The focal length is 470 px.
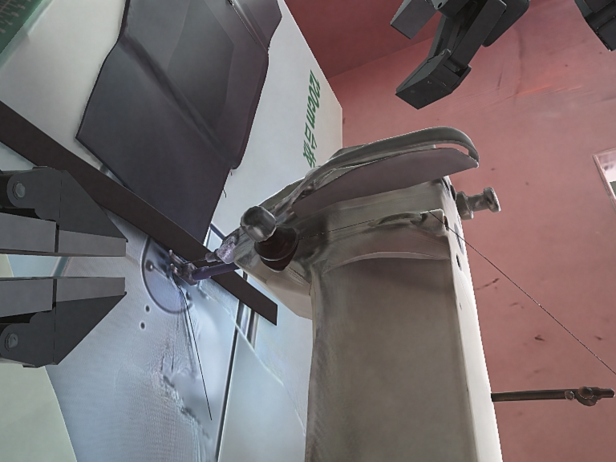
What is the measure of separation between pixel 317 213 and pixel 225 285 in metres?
0.173

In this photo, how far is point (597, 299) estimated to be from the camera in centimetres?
71.2

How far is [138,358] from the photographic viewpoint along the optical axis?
0.319 meters

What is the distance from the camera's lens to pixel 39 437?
23.9cm

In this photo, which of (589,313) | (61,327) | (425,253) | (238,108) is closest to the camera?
(61,327)

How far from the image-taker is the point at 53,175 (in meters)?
0.124

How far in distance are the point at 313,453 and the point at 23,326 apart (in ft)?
0.441

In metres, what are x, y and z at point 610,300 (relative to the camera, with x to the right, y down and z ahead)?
(0.446, 0.102, 0.703)

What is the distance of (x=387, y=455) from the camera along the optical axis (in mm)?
187

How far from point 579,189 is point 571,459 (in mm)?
444

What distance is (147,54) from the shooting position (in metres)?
0.400

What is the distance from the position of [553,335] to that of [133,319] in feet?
2.065

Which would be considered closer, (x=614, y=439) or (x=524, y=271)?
(x=614, y=439)

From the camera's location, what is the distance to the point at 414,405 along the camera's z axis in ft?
0.639

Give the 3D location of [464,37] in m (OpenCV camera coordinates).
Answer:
(0.115, -0.143, 0.351)

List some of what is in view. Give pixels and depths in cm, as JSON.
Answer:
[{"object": "flat strip", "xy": [4, 118], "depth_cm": 26.9}, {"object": "machine tension knob", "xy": [257, 224], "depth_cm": 25.4}]

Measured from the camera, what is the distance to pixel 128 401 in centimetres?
30.4

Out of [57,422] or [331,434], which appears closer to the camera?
[331,434]
